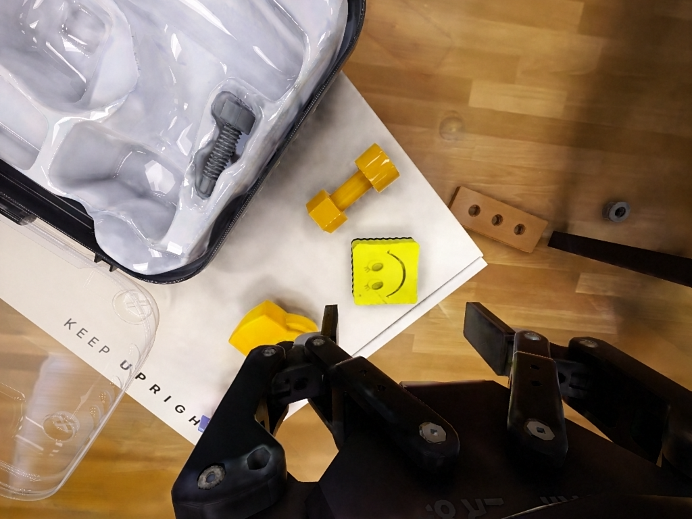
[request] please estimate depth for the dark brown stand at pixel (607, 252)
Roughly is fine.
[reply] About 11 in.
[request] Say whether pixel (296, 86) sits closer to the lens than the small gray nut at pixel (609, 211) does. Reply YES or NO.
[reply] YES
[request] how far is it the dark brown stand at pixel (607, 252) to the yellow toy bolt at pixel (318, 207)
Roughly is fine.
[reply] Roughly 11 in in a straight line.
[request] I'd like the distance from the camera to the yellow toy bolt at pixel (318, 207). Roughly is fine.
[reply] 8 in, roughly.
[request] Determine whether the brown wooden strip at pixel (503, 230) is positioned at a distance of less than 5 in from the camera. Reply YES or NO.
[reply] NO
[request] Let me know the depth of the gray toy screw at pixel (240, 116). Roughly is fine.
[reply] It's roughly 6 in from the lens.
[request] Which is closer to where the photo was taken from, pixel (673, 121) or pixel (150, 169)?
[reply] Pixel (150, 169) is closest.
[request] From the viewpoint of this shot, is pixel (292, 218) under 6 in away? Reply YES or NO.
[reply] NO
